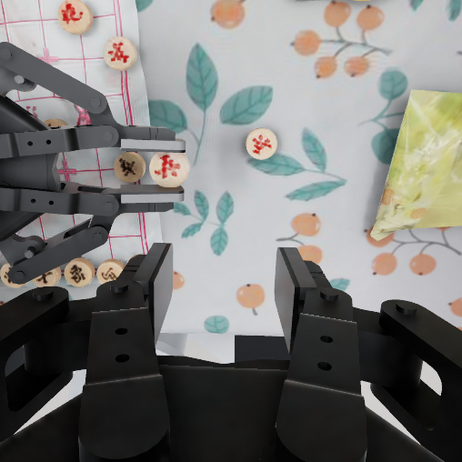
Prompt: Compute the up-down displacement of the wooden chess piece red soldier seen at [175, 174] from the gripper's pointing axis in the gripper frame. (in cm)
Response: Up by 1.8 centimetres.

Prompt: how much distance between gripper fingers and the wooden chess piece red cannon seen at [68, 10]
(in cm)
Response: About 25.5 centimetres.

Prompt: Distance of the green snack bag seen at [446, 170] from the gripper fingertips? (in cm)
Response: About 23.9 centimetres.

Prompt: Where along the depth axis is the wooden chess piece red soldier seen at [175, 174], counting from the camera? (in cm)
Response: About 25.4 centimetres.

Prompt: whats the distance to the point at [115, 278] from the gripper fingers
(in cm)
Response: About 22.8 centimetres.

Prompt: How far in front of the tool tip does the point at [106, 95] sit along the approach axis, ignoring sideways offset? (in cm)
Response: About 19.5 centimetres.

Prompt: Which direction along the image's vertical axis must the gripper shift to point at the point at [106, 95]?
Response: Up.

Prompt: left or right of the gripper, the wooden chess piece red soldier seen at [175, 174]?
Response: Left.

